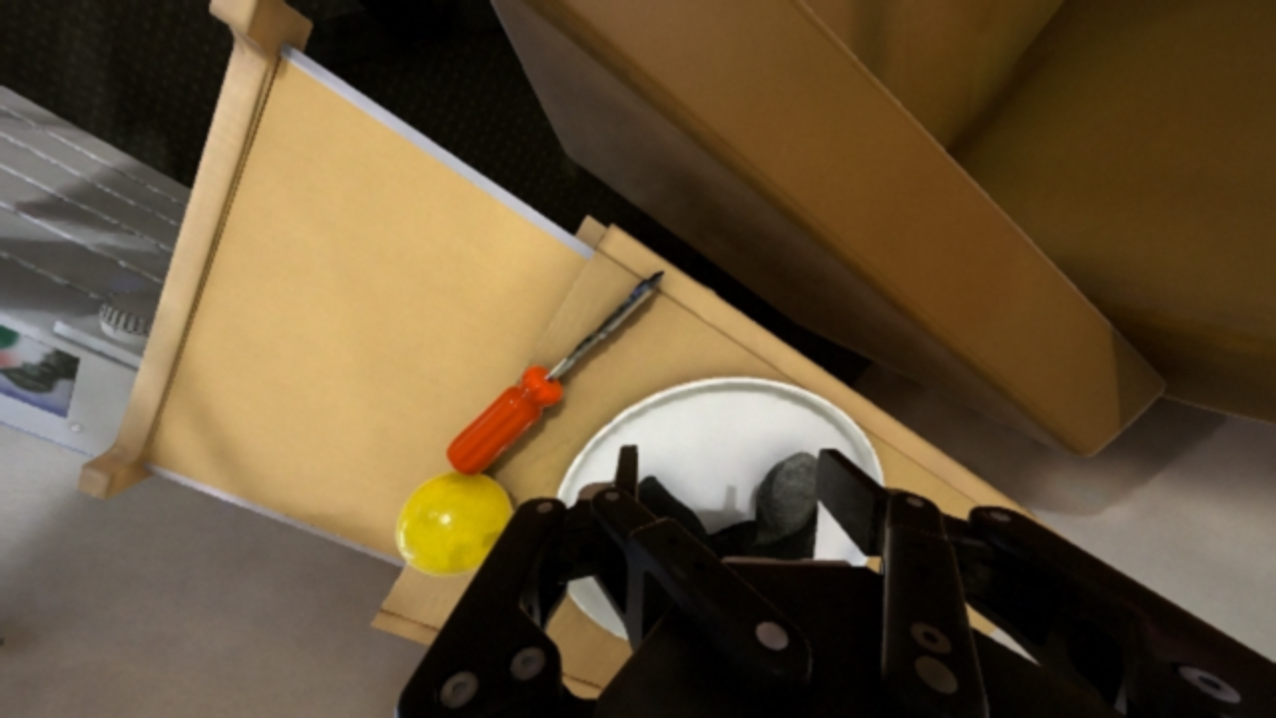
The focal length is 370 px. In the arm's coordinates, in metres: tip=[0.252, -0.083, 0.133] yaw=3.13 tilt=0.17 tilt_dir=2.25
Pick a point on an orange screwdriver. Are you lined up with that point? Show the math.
Orange screwdriver: pixel (477, 445)
Spot straight below the gripper: (676, 372)
Gap right in the image ≈ -0.137 m
Gap up in the image ≈ -0.038 m
Image right, in the arm's axes = (cos(yaw), sin(yaw)) = (cos(3.13), sin(3.13)) = (-1.000, 0.012)
Image up, in the arm's axes = (-sin(yaw), cos(yaw)) = (-0.012, -1.000)
Move = gap right × image right + gap up × image up = -0.137 × (-1.000, 0.012) + (-0.038) × (-0.012, -1.000) = (0.137, 0.036) m
Goal = tip + move = (0.252, -0.083) + (0.137, 0.036) = (0.389, -0.047) m
Length of the move = √(0.137² + 0.036²) = 0.142 m
Lined up (within 0.02 m)? 0.142 ≥ 0.02, so no
